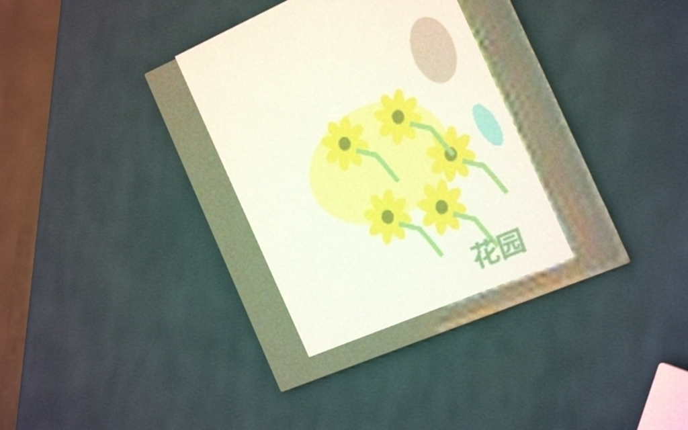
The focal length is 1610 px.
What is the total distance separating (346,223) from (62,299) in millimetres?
144

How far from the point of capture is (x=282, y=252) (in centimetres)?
68.7

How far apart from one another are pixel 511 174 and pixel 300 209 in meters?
0.094

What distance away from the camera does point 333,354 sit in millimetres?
675

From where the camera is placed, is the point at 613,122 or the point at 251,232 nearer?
the point at 613,122

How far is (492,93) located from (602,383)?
126 mm

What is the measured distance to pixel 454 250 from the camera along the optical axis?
658mm

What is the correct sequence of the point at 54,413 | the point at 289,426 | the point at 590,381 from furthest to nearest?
the point at 54,413 > the point at 289,426 > the point at 590,381

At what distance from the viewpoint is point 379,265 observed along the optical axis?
2.197 feet

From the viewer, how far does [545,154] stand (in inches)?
25.44

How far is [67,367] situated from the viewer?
726 millimetres

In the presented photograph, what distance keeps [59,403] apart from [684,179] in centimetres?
29.7

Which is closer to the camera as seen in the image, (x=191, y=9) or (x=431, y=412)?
(x=431, y=412)

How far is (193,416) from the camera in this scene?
0.700 metres

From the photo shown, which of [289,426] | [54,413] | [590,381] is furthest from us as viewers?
[54,413]

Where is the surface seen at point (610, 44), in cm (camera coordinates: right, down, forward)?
(10.6, -6.8, 64.2)

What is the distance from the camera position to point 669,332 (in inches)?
24.62

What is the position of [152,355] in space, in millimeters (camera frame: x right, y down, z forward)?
(-85, 62, 710)

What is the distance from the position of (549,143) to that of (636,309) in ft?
0.245

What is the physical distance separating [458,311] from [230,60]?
15.1 cm

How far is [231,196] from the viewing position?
698 mm

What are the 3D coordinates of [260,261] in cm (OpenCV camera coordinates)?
(-3.6, 2.0, 69.1)
